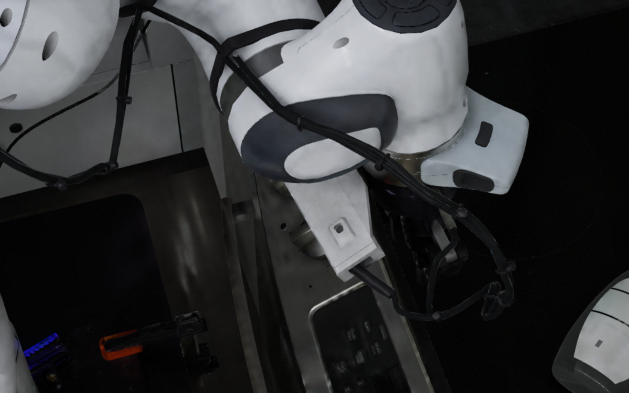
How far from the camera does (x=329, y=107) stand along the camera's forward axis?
945 millimetres

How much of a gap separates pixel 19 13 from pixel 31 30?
0.012 metres

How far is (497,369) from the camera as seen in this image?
55.00 inches

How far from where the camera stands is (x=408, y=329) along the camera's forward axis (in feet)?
4.652

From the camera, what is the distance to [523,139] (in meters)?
1.056

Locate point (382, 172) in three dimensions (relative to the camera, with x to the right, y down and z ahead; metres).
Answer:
(0.052, -0.018, 1.058)

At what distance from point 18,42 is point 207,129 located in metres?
1.545

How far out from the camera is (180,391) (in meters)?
1.425

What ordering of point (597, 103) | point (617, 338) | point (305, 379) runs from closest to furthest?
point (617, 338) < point (305, 379) < point (597, 103)

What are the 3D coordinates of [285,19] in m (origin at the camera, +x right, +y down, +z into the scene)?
(-0.020, -0.122, 0.975)

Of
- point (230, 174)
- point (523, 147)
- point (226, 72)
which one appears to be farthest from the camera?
point (230, 174)

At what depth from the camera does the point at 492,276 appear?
1.455 m

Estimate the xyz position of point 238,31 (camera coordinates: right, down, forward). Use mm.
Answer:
(-53, -115, 979)

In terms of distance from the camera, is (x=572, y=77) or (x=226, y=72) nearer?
(x=226, y=72)

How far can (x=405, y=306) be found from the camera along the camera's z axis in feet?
4.708

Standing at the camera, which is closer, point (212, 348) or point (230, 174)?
point (230, 174)

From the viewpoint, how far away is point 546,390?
1385 millimetres

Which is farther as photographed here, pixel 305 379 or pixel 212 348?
pixel 212 348

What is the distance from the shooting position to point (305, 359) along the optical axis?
1.457 m

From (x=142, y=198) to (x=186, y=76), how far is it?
39.0 cm

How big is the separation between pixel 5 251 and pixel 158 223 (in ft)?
3.499

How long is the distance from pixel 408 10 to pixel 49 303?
685 millimetres

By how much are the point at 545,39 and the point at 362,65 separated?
73.1 cm
